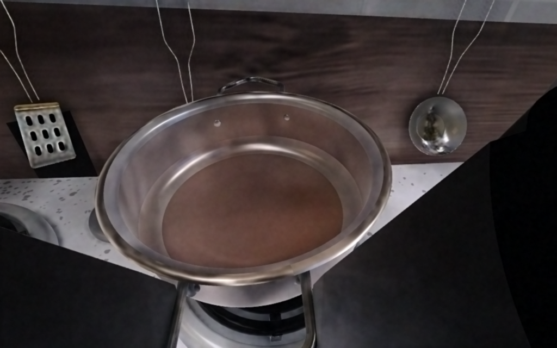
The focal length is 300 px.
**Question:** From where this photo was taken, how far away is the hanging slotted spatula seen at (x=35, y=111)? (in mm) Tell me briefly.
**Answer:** Looks like 204 millimeters.

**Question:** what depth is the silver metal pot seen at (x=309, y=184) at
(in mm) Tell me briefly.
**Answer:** About 136 millimeters.

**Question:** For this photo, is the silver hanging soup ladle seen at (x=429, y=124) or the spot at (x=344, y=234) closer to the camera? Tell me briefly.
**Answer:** The spot at (x=344, y=234), I think.

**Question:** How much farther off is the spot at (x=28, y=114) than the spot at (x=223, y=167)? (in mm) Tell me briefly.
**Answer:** Around 57 millimeters deeper.

